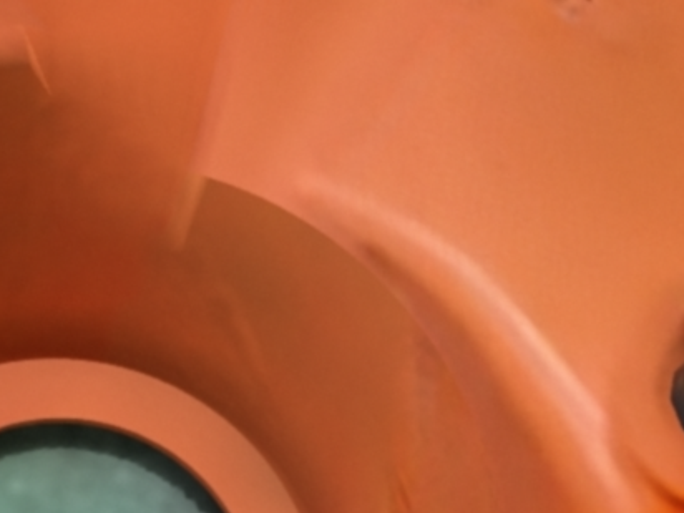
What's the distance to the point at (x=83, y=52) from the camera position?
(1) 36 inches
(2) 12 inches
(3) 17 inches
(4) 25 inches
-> 2
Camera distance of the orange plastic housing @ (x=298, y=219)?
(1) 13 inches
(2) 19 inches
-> 1
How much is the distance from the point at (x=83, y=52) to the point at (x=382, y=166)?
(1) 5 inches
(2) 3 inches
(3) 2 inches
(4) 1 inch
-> 2
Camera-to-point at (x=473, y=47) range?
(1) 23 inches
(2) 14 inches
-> 2
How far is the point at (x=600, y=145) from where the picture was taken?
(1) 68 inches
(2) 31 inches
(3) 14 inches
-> 3
